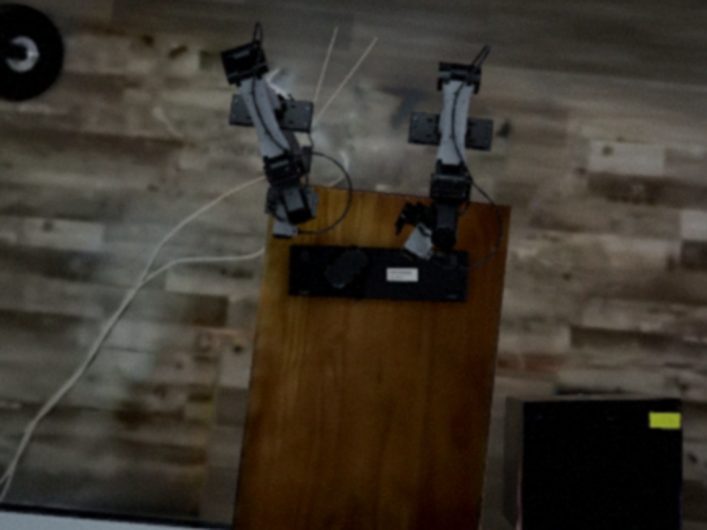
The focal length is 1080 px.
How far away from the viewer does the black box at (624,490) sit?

The black box at (624,490) lies at roughly 2.87 m from the camera.

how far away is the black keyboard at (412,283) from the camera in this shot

The black keyboard at (412,283) is at a depth of 2.68 m.

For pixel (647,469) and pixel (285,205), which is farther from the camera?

Of pixel (647,469) and pixel (285,205), the more remote from the camera is pixel (647,469).

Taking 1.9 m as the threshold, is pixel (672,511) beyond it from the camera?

Yes.

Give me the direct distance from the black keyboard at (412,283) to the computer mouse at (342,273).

From the black keyboard at (412,283) to the computer mouse at (342,273) it is 0.18 m.

